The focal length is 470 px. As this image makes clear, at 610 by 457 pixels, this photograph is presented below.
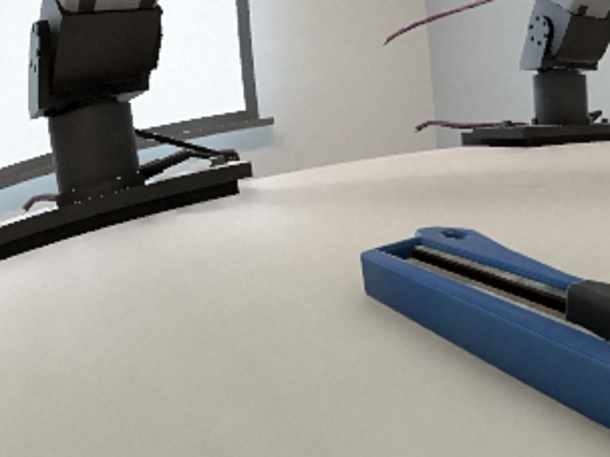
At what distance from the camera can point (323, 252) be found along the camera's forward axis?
133 mm

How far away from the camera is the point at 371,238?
0.140m

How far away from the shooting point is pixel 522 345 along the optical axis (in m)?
0.051

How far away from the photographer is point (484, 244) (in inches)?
3.30

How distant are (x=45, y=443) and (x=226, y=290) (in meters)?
0.061

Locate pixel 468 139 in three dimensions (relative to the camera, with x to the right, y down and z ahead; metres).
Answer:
(0.174, -0.101, 0.494)

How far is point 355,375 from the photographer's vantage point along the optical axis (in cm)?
6.4

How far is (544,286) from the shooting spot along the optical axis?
0.062 m

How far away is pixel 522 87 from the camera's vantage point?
5.630 feet

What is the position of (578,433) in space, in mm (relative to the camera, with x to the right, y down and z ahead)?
(28, 22, 41)

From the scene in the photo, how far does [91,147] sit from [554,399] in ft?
0.992

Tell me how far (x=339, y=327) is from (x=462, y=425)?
0.118ft

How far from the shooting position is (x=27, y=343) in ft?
0.344

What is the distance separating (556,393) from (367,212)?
139 millimetres

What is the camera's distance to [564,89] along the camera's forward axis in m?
0.431

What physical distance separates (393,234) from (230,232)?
74 millimetres

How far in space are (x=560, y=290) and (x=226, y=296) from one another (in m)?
0.074

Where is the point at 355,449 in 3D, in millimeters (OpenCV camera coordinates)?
(5, 24, 48)
